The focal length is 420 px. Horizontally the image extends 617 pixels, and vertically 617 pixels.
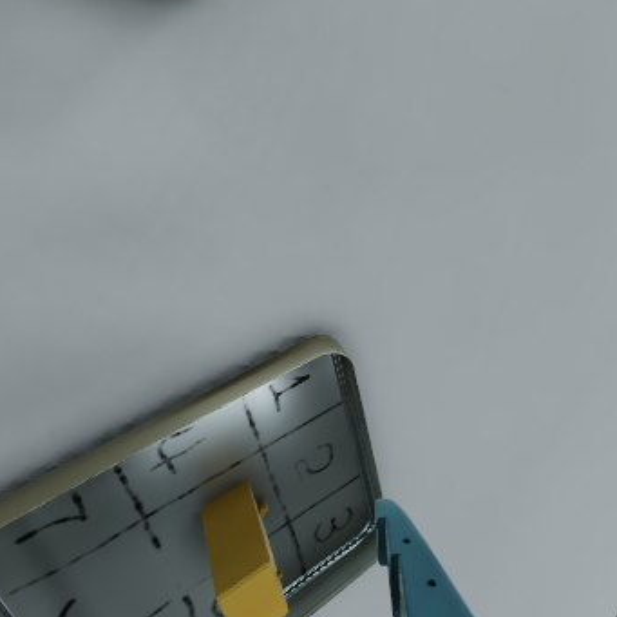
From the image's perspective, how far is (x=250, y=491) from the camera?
259 millimetres

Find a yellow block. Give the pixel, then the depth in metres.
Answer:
(257, 605), 0.246 metres

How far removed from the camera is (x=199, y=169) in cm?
16.1

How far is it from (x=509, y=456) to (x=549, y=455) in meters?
0.060

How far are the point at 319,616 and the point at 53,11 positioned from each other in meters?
0.381

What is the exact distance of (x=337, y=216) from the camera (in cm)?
19.9

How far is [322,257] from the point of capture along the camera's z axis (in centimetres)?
20.9

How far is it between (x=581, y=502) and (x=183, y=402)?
0.458 meters

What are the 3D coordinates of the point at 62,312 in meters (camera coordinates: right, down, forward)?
(-0.091, -0.007, 0.176)

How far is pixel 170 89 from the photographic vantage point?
13.9 centimetres

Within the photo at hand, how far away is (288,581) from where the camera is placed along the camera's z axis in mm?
327

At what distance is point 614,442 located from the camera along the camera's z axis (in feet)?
1.570

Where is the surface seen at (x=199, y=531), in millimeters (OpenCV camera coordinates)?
(-51, 93, 270)

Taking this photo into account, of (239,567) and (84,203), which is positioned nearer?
(84,203)

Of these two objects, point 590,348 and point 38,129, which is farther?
point 590,348

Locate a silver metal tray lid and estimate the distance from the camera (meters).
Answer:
(62, 592), 0.251 meters

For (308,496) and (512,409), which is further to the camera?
(512,409)

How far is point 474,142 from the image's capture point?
0.675 feet
